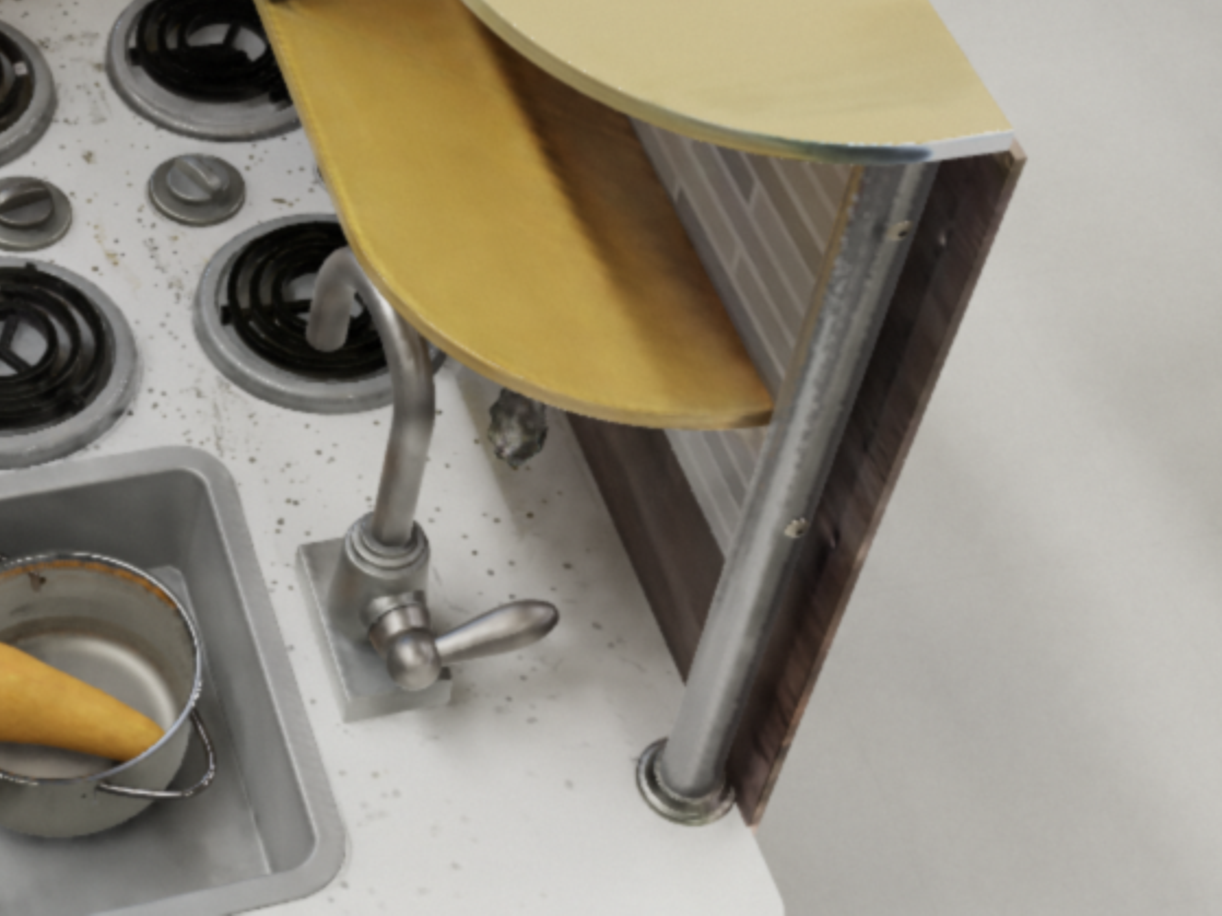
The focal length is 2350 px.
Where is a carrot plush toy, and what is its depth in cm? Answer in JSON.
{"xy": [64, 705], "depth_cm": 108.9}
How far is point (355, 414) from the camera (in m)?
1.180
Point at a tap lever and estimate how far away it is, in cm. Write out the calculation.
Location: (414, 663)
Endpoints: (382, 659), (536, 599)
Size in the image = sqrt((536 - 382)**2 + (659 - 599)**2) = 165 px
Physical size ~ 7.3 cm
Distance = focal length * physical size / size in the image = 2350 * 7.3 / 165 = 104.0 cm
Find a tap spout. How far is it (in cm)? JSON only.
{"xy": [335, 315], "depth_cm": 103.0}
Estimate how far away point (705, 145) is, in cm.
90.8
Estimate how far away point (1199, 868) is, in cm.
172.4
